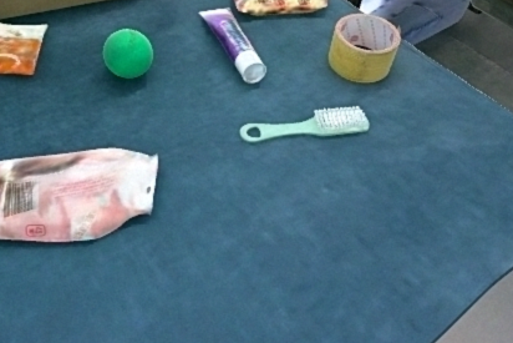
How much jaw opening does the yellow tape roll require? I'd estimate 9 cm.
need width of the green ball Probably around 6 cm.
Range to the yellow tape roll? 69 cm from the camera.
